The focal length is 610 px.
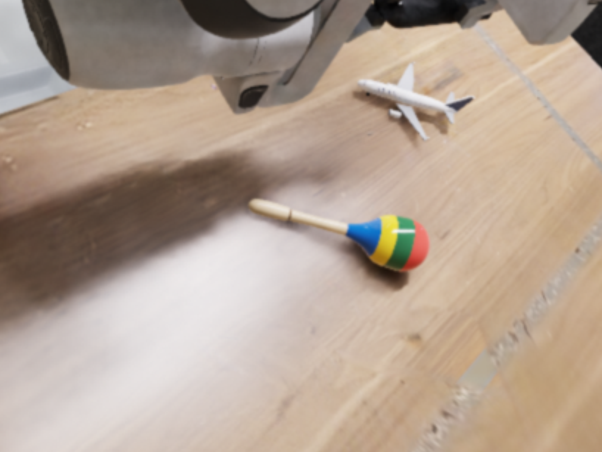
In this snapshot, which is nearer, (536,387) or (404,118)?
(536,387)

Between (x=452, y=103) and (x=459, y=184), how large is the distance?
0.354 ft

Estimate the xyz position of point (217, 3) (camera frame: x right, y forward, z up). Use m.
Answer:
(-0.039, 0.282, 0.103)

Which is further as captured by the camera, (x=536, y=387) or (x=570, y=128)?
(x=570, y=128)

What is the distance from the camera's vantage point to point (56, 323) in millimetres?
483

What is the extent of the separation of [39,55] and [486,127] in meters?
0.84

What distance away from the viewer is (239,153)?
2.117 feet

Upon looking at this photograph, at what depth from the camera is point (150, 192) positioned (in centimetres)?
57.8

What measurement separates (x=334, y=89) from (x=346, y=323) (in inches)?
12.17

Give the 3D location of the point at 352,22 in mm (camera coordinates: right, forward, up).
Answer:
(41, 489, 162)

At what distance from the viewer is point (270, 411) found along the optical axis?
1.717 ft

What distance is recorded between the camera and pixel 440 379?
2.020ft

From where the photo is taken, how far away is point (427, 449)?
57.0 centimetres

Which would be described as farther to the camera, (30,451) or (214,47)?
(30,451)

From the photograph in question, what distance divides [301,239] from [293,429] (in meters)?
0.19

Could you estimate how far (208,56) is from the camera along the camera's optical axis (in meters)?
0.39

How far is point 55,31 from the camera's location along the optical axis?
348mm
